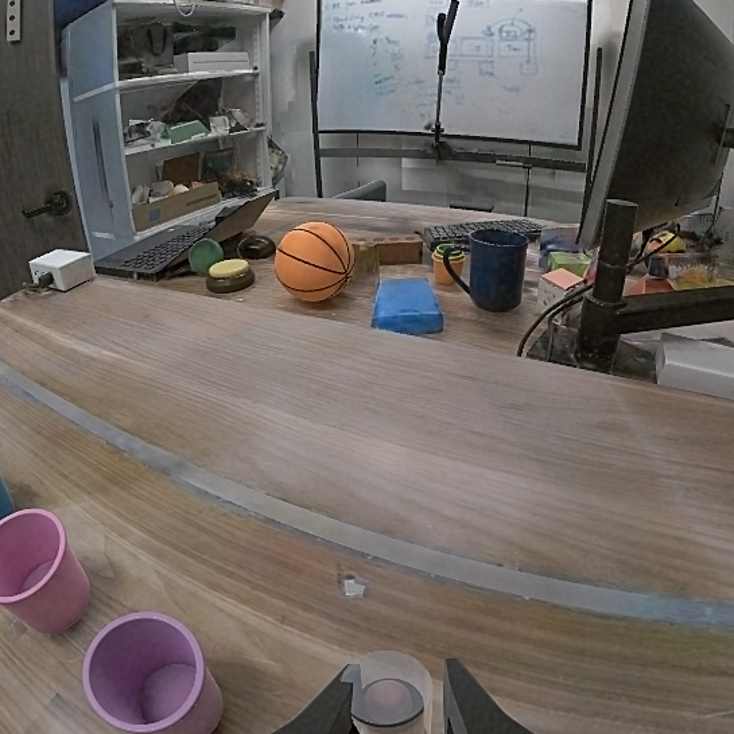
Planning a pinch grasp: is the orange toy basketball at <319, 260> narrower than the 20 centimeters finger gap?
Yep.

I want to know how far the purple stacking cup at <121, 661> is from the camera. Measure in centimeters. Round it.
17 centimeters.

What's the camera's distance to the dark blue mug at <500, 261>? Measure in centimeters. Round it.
62 centimeters.

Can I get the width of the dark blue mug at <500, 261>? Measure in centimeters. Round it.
11 centimeters.

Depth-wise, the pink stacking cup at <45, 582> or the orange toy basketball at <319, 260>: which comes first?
The pink stacking cup.

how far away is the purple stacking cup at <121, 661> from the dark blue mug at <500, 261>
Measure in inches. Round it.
23 inches.

